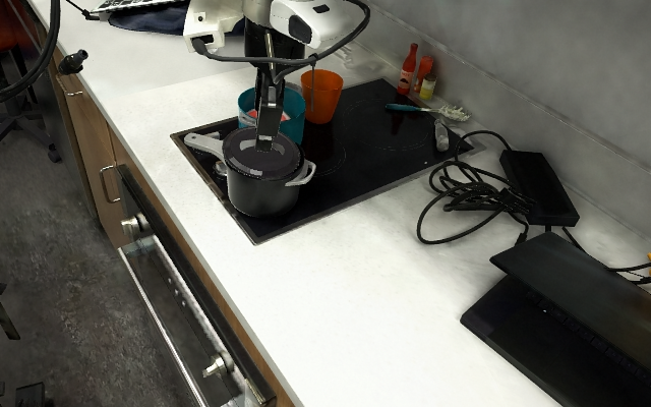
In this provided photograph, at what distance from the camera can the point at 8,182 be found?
2004 mm

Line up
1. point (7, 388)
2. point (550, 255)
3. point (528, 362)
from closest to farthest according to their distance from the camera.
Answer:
point (528, 362), point (550, 255), point (7, 388)

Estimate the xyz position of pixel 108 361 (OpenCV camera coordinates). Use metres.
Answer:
(-0.642, 0.468, 1.494)

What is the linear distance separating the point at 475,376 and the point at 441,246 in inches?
8.19

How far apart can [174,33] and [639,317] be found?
105.0 cm

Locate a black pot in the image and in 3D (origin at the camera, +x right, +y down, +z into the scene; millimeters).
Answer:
(269, 196), at (-79, -9, 710)

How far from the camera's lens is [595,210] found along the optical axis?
33.39 inches

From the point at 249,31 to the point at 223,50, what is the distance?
0.597 meters

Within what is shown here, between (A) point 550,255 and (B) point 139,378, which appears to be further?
(B) point 139,378

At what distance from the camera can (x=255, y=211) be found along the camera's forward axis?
730 mm

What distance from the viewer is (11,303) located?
160.5cm

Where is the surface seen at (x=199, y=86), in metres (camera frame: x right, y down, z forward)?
(-0.252, -0.234, 1.013)

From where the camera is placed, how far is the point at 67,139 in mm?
1558

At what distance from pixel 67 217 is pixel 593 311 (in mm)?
1842

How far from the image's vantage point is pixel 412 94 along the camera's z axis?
1.076 m

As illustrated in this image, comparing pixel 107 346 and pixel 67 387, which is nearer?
pixel 67 387

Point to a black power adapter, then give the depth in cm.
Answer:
(535, 174), 86.3 cm

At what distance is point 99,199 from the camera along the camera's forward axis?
62.25 inches

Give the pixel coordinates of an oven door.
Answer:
(190, 356)

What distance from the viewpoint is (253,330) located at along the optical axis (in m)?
0.614
